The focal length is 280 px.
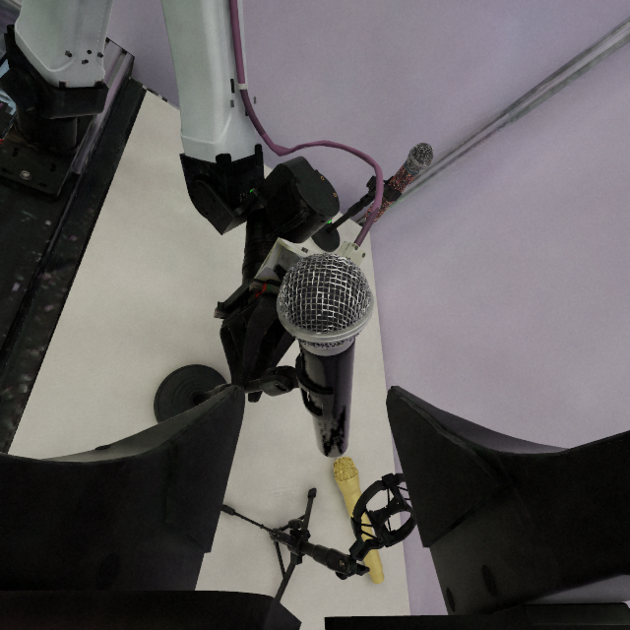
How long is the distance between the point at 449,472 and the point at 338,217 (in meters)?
0.90

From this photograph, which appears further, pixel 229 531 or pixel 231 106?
pixel 229 531

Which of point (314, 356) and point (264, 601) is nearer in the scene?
point (264, 601)

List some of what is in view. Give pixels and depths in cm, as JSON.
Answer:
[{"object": "black tripod microphone stand", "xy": [346, 562], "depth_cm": 33.8}, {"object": "black round base stand", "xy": [326, 236], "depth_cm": 79.8}]

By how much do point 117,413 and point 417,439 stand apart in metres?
0.43

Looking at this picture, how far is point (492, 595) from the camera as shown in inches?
2.51

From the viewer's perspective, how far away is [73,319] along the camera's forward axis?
0.39 m

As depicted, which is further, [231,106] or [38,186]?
[38,186]

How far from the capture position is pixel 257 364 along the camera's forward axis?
0.31 meters

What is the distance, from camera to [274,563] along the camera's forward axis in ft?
1.50

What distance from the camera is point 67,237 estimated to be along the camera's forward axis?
43.1cm

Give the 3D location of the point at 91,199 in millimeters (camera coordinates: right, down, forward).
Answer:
(-370, -191, 469)

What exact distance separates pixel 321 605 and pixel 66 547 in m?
0.64

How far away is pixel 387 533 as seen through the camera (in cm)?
34.0

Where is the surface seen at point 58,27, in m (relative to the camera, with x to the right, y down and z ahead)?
(-0.251, -0.282, 0.278)

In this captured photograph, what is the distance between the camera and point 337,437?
0.838 ft

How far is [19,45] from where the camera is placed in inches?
12.05

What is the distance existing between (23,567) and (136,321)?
1.539ft
